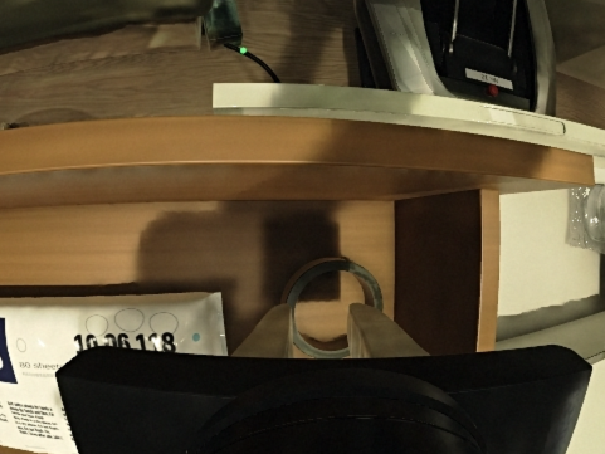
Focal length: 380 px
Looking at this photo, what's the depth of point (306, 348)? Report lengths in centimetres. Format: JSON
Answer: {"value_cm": 21.8}
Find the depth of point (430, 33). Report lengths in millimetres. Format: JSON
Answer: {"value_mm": 660}
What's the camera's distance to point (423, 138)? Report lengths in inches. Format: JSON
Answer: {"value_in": 4.1}
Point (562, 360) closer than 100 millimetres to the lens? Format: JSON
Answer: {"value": true}
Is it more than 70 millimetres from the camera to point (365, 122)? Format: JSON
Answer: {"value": true}
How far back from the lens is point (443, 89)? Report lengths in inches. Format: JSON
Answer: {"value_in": 24.9}
